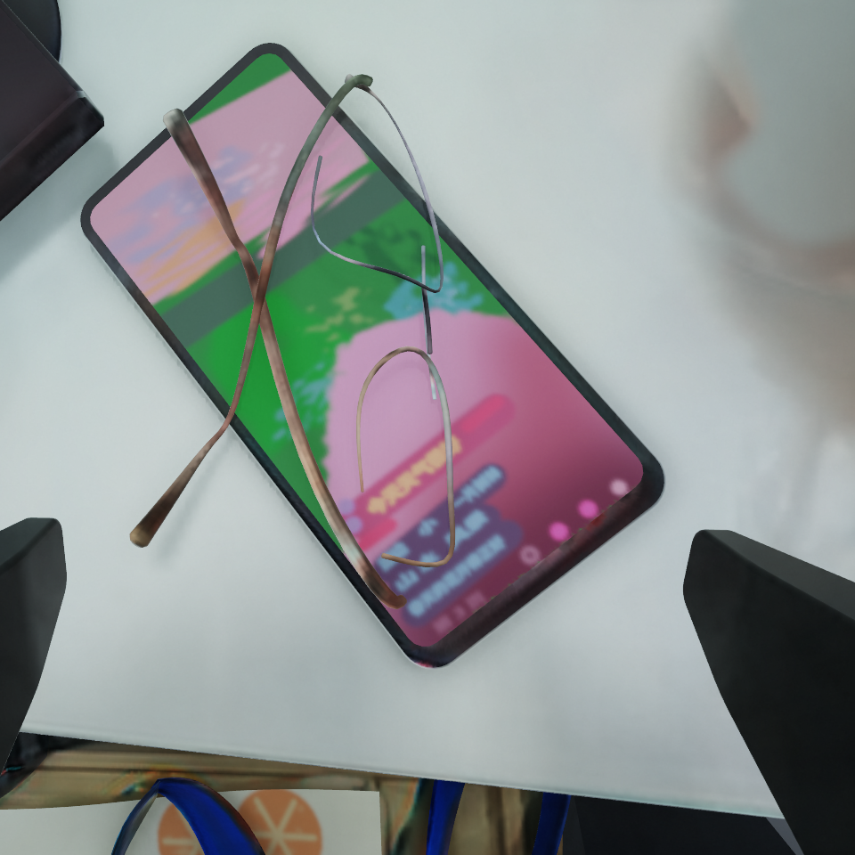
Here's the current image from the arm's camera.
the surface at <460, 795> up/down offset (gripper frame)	down: 237 mm
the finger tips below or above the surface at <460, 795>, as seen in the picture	above
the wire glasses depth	204 mm
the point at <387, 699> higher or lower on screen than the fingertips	lower
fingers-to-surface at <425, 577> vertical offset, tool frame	down: 56 mm
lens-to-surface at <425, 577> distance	214 mm
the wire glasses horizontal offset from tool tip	left: 48 mm
